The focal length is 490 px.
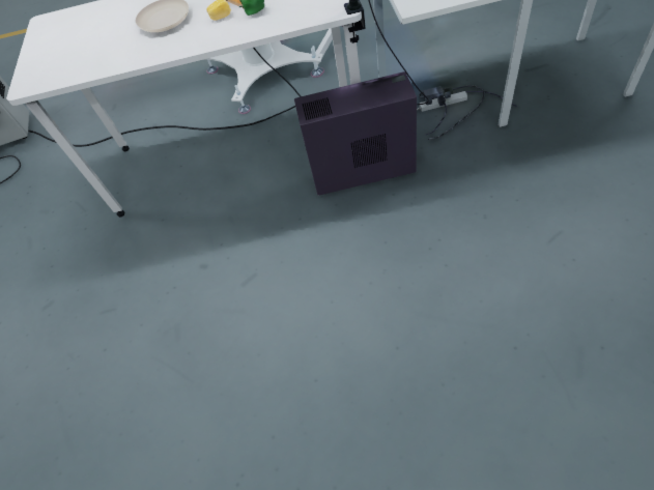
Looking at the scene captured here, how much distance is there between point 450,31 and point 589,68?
2.723 ft

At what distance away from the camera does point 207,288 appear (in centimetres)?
224.2

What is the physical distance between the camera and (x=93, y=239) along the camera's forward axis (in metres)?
2.505

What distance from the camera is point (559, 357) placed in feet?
6.055

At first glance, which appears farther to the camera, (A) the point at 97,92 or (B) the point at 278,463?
(A) the point at 97,92

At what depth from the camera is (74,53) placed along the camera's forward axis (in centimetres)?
200.1

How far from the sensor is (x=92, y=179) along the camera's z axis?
233.8cm

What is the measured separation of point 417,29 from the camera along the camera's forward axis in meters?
3.088

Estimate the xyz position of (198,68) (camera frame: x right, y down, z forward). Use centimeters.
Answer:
(-83.0, -113.9, 319.2)

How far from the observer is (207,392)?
1969mm

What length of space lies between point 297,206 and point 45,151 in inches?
65.69

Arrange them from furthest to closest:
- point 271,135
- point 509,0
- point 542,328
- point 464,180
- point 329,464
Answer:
point 509,0 > point 271,135 > point 464,180 > point 542,328 > point 329,464

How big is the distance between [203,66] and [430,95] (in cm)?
149.1

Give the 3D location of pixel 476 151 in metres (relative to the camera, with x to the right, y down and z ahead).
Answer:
(0.743, -0.464, 2.463)

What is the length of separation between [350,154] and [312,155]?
0.178 meters

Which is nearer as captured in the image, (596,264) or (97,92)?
(596,264)

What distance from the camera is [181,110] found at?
9.780 feet
